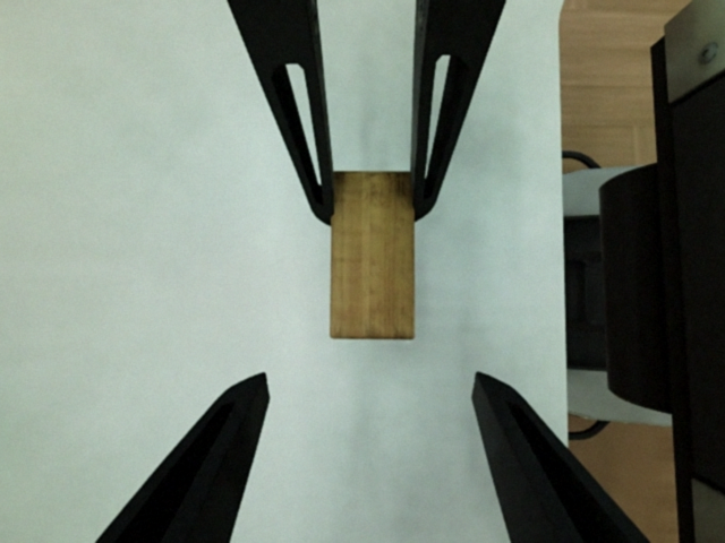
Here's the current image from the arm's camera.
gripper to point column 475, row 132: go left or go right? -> right
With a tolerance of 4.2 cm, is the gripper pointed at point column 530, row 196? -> no
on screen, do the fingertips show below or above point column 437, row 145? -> below
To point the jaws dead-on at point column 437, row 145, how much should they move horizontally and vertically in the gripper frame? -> right: 2 cm and up: 5 cm
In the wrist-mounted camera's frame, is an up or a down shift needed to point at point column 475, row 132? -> up
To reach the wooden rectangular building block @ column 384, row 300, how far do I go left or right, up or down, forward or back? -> right: 0 cm, up: 0 cm and forward: 4 cm
